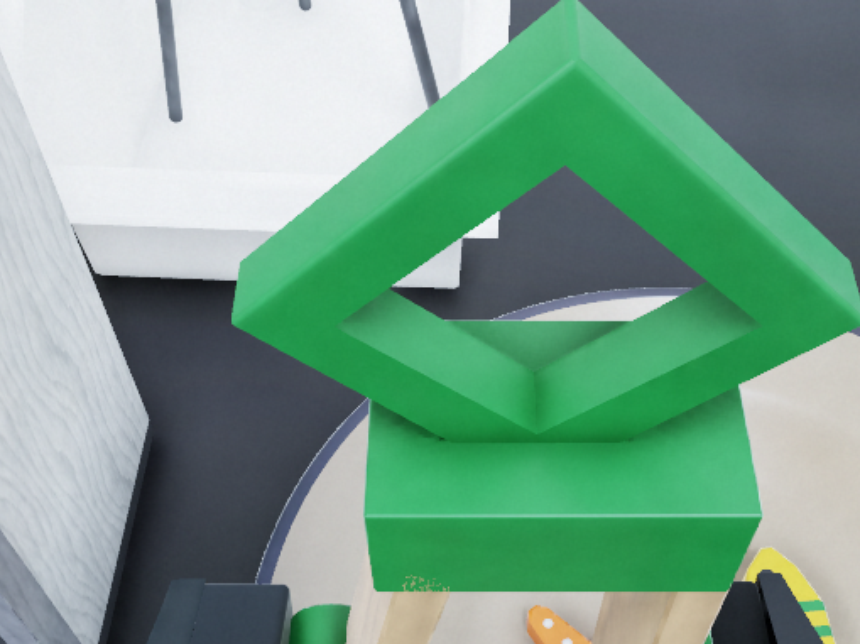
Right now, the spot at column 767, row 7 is seventeen inches from the gripper tips.
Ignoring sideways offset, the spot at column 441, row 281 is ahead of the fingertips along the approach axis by ten inches.
